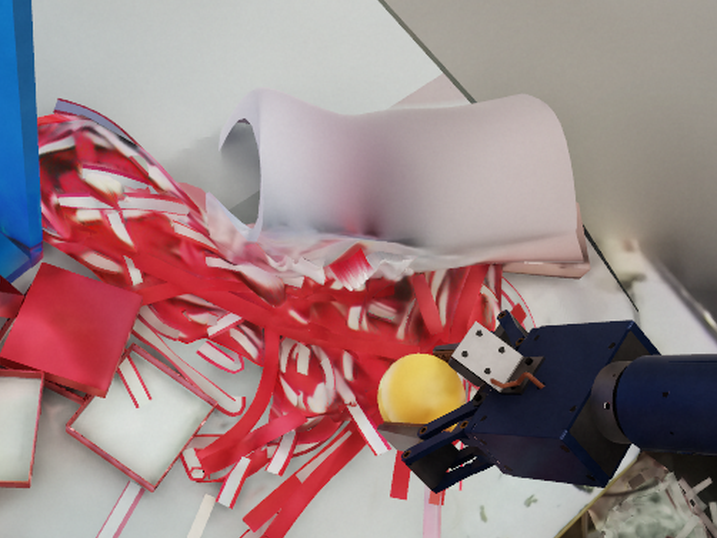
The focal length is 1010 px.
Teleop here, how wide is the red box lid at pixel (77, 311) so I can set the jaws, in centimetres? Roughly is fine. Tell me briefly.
Best guess: 9 cm.
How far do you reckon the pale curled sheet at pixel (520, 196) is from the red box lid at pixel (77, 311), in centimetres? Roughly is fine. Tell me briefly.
It comes to 41 cm.
